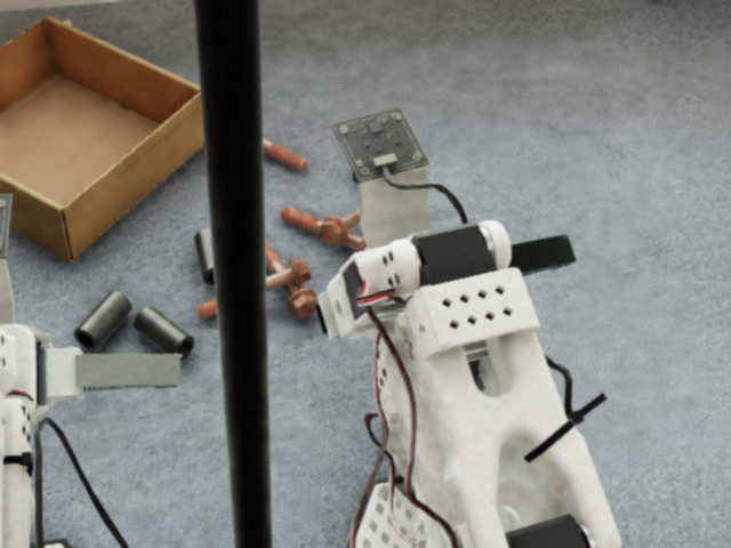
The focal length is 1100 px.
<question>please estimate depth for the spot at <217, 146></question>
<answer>224 millimeters</answer>
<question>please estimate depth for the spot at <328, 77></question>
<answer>858 millimeters</answer>
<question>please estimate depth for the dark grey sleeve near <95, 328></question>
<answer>658 millimeters</answer>
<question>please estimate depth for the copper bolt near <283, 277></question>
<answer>688 millimeters</answer>
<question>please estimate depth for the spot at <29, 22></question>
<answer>884 millimeters</answer>
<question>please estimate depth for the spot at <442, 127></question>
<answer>825 millimeters</answer>
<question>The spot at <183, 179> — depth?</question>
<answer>772 millimeters</answer>
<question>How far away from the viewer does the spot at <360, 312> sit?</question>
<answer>519 millimeters</answer>
